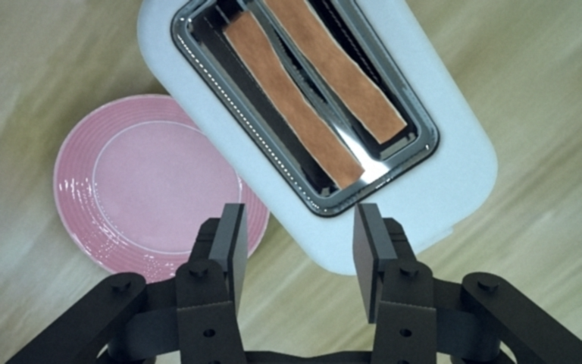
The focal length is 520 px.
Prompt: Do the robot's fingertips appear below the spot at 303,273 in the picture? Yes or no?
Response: No.

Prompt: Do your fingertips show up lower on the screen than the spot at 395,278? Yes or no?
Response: No.

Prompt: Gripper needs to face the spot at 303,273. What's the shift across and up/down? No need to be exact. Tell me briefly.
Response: 0.01 metres right and 0.21 metres down.

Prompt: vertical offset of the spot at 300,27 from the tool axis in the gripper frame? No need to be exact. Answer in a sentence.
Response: Shift 0.05 metres up.

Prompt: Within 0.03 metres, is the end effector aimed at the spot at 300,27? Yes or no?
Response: No

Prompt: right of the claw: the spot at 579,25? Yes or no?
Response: Yes

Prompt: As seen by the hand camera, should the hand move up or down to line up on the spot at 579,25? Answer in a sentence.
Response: Nudge it up.

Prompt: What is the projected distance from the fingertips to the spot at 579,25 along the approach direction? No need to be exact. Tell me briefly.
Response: 0.29 metres ahead.

